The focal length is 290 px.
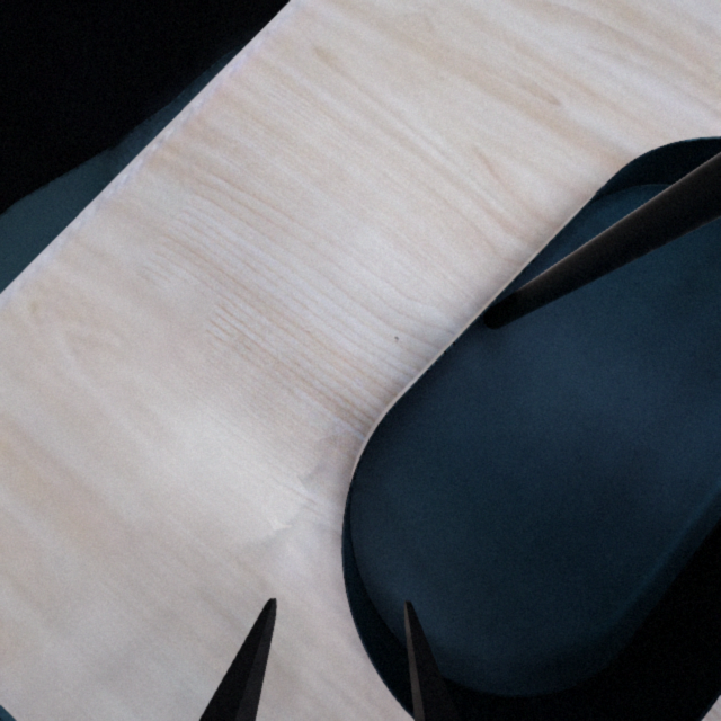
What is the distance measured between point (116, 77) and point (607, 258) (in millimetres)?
1247

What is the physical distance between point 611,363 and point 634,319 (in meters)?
0.028

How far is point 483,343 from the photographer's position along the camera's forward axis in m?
0.152

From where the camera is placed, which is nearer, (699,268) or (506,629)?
(506,629)

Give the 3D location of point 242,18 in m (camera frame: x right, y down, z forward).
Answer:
(-0.355, -1.031, 0.879)

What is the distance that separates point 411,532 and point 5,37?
1.223 m

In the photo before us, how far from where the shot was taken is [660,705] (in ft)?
0.364

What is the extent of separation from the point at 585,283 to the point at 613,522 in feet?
0.399

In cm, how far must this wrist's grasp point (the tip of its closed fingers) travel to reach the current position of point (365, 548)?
5.8

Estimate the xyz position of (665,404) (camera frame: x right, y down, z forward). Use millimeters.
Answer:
(155, 23, 148)

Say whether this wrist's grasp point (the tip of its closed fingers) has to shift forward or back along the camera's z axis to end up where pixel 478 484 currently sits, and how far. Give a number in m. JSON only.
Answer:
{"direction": "forward", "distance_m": 0.059}

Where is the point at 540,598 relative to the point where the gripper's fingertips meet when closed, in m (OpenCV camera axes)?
(0.089, 0.040, 0.052)

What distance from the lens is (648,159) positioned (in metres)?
0.143

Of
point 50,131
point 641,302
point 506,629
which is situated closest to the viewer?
point 506,629

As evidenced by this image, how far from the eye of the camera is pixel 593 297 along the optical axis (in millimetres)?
156

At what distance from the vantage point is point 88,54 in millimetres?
727

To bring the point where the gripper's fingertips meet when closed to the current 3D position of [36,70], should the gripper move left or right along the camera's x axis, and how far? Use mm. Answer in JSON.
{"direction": "left", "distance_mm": 761}

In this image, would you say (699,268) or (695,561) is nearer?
(695,561)

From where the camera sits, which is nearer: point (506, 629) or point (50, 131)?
point (506, 629)

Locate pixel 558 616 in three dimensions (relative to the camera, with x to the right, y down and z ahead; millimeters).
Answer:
(91, 117, 133)

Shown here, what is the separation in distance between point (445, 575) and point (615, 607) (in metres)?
0.079

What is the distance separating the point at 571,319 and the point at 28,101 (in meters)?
1.237

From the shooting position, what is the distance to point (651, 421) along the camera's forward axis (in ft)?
0.482

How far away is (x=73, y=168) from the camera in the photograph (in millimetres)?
862

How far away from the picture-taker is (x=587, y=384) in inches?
5.89

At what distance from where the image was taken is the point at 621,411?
0.148 metres

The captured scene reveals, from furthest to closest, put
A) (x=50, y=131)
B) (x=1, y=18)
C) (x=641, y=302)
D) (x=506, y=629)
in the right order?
(x=50, y=131), (x=1, y=18), (x=641, y=302), (x=506, y=629)
